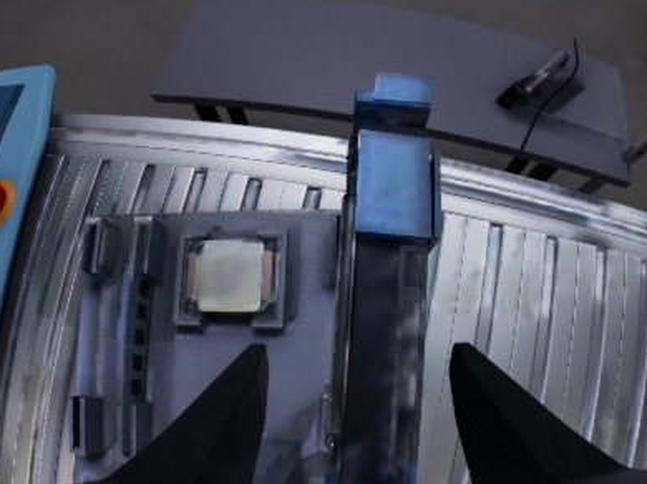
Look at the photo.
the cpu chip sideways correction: Left 8.0 centimeters
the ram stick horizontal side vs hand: Left
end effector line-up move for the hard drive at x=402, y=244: Right 0.9 centimeters, up 3.1 centimeters
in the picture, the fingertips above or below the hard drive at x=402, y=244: Below
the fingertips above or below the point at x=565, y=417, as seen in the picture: Above
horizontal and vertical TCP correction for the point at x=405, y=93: Right 1.1 centimeters, up 6.5 centimeters
